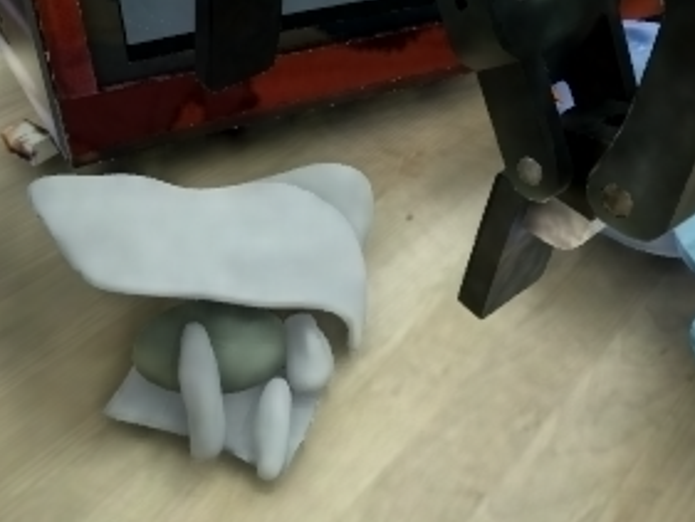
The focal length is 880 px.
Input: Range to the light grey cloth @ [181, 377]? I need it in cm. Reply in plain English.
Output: I'd estimate 38.5 cm.
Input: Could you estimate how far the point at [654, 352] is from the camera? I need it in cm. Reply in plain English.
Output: 44.8 cm, roughly.
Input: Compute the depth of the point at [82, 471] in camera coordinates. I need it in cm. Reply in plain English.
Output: 38.8 cm from the camera.
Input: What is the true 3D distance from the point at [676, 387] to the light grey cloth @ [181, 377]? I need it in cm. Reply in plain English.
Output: I get 23.6 cm.
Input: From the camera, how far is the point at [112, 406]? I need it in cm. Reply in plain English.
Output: That's 40.6 cm.
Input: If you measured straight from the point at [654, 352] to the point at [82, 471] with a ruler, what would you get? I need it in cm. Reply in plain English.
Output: The distance is about 28.3 cm.
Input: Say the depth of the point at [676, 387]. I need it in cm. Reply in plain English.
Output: I'd estimate 43.0 cm.
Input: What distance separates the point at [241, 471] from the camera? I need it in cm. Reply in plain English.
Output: 38.9 cm, roughly.
